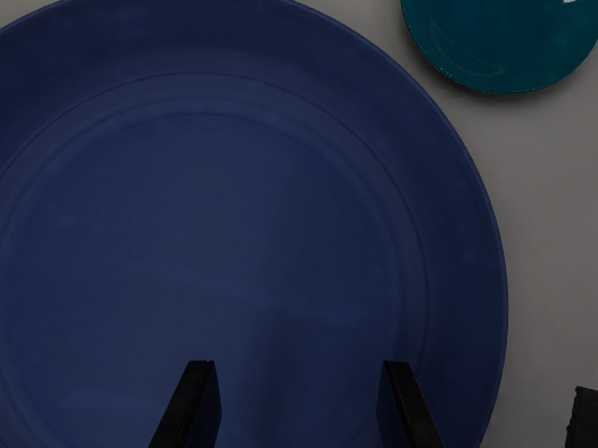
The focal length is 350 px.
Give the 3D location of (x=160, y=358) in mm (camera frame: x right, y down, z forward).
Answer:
(-61, 61, 152)

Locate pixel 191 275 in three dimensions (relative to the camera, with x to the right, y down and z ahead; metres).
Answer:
(-0.048, 0.024, 0.157)

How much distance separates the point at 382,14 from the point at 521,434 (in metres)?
0.217

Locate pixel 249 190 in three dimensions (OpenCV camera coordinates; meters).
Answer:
(-0.022, -0.014, 0.164)

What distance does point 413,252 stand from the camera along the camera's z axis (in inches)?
6.27

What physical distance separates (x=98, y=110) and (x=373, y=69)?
124mm

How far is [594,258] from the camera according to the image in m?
0.170

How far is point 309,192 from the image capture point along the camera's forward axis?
164mm

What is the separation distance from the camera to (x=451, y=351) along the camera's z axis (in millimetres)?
145

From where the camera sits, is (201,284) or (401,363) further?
(201,284)

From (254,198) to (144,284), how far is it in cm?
6.2

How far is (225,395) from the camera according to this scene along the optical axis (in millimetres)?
149

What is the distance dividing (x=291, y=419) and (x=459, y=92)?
0.176m

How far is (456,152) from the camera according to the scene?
0.461ft

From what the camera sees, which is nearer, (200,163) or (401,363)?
(401,363)

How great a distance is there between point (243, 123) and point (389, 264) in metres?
0.093

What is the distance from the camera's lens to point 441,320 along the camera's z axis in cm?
15.1

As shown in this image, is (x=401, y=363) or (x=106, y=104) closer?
(x=401, y=363)

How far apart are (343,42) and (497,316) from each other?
12.3cm

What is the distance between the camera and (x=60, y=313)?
0.508ft

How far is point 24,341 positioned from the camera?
153 millimetres
